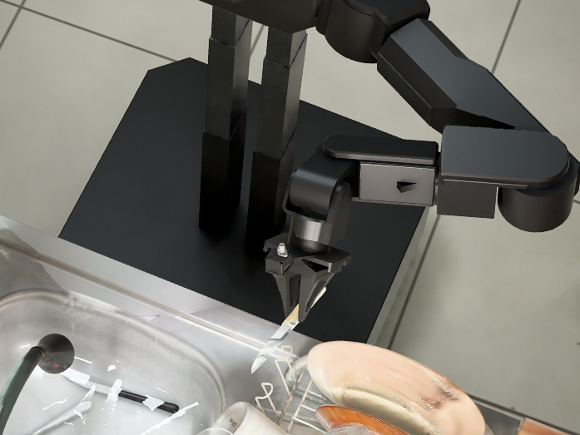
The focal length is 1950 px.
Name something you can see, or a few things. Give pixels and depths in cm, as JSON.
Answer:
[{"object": "steel sink basin", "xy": [185, 348], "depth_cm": 290.0}, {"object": "wire dish rack", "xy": [294, 378], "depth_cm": 279.6}, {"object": "cream handled knife", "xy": [272, 344], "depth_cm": 254.3}, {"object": "black spray tap", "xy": [58, 353], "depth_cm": 254.9}]

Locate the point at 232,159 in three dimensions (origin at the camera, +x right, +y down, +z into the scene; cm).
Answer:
(-10.1, -10.2, 342.4)

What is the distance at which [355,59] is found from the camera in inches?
106.90

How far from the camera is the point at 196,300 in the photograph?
2.923m

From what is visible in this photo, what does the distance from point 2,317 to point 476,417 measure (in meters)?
0.755

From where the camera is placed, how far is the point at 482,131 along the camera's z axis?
2527 millimetres

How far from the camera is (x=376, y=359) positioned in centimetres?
262.5

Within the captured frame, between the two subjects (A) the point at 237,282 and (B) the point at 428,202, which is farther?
(A) the point at 237,282

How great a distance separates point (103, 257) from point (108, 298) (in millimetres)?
66

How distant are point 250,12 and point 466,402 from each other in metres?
0.626

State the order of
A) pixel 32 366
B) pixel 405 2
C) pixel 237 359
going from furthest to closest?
pixel 237 359 → pixel 405 2 → pixel 32 366

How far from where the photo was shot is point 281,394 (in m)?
2.867

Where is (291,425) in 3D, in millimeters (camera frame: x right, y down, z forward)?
(2, 293, 2741)

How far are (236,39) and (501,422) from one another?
73.9cm

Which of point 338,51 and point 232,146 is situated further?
point 232,146

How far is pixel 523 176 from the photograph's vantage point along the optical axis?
2.486 meters

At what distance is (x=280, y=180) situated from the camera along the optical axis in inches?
134.30

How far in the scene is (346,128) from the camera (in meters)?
3.771
